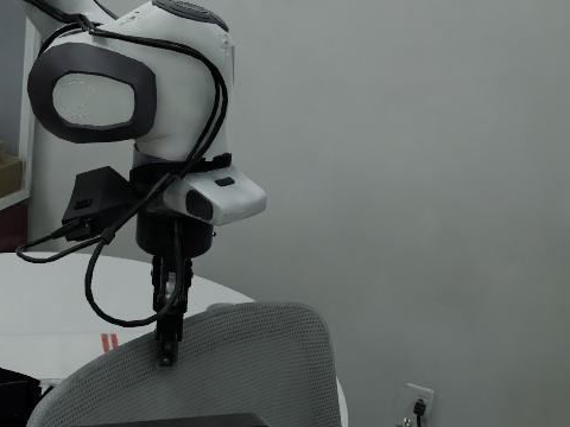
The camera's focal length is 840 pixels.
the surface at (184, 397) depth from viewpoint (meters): 0.87
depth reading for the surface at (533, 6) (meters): 1.63
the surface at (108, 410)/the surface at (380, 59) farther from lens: surface at (380, 59)
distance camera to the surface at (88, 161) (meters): 2.03
